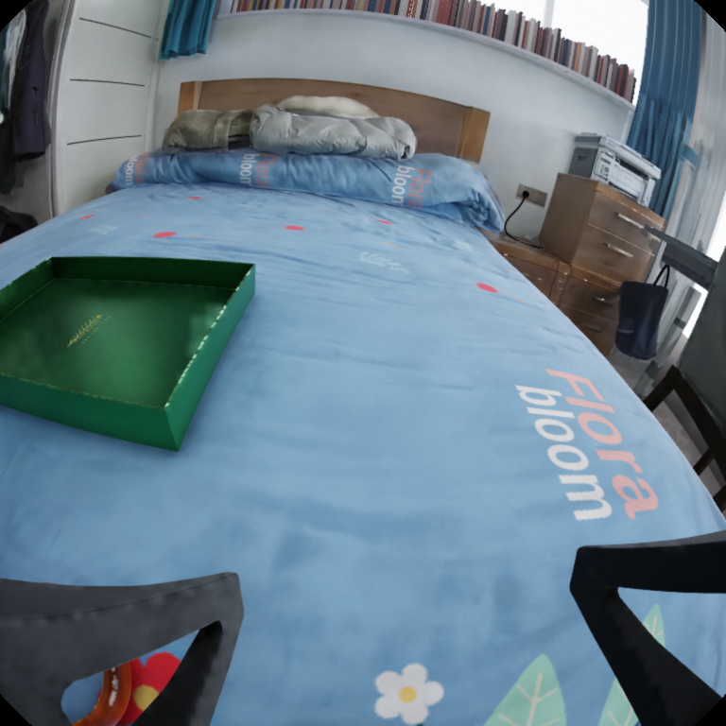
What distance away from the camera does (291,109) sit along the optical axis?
1.080 metres

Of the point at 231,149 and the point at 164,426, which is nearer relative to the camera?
the point at 164,426

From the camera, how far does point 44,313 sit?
25.0 centimetres

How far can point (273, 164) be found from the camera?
103.2 cm

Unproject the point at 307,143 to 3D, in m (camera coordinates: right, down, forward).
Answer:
(-0.192, -0.765, 0.997)

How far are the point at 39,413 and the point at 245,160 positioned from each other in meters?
1.177

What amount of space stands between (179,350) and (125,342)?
0.056 m

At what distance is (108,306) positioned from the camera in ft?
0.918

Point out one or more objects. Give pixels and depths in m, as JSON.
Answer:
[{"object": "long blue bedding roll", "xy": [461, 201], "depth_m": 1.102}, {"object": "green box tray", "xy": [149, 351], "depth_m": 0.239}]

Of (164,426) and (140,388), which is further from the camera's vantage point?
(140,388)

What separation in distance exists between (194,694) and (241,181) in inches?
51.95

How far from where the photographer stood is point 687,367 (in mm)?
619

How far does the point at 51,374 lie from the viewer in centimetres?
19.0

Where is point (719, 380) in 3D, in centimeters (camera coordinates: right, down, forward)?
(84.3, 4.1, 47.9)

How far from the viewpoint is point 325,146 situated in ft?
3.320

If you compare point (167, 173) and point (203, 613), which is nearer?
point (203, 613)

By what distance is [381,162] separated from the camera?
1100 millimetres

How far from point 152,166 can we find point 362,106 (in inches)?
34.32
